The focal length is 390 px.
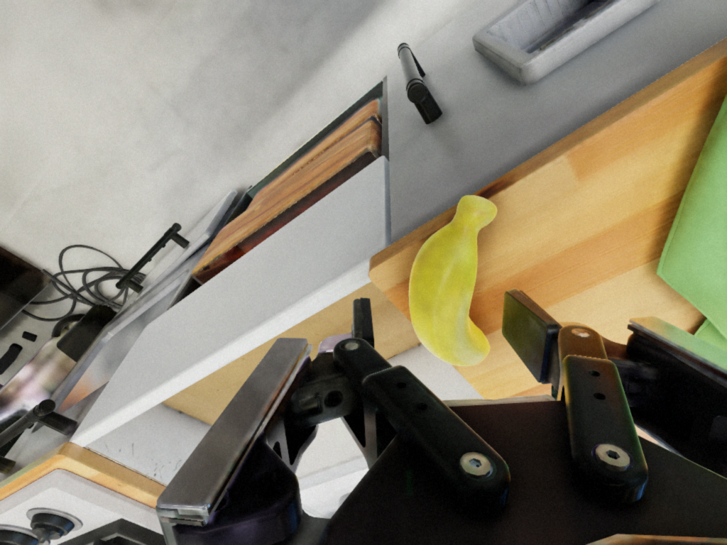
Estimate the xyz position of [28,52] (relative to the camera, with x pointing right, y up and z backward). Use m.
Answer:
(-0.568, 0.374, -0.661)

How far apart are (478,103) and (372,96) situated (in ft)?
1.357

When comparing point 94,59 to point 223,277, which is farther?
point 94,59

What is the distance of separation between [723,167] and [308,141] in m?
0.630

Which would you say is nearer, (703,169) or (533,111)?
(703,169)

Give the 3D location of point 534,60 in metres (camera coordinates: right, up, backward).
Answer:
(0.104, 0.129, -0.237)

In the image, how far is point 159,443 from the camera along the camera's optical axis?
39.6 centimetres

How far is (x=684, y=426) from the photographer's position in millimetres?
112

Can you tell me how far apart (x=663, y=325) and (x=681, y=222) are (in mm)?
75

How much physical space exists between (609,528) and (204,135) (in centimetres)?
80.8

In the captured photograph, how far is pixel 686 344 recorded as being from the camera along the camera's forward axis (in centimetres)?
10.6

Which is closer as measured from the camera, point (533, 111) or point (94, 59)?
point (533, 111)

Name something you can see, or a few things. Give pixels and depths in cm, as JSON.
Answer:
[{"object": "yellow banana", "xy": [452, 279], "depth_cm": 16.4}, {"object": "stove knob", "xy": [40, 529], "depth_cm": 35.8}]

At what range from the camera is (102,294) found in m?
0.986

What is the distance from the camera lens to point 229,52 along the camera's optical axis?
0.649m

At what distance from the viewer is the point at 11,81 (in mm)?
691

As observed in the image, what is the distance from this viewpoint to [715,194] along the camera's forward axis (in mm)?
149

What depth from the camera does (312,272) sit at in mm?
251
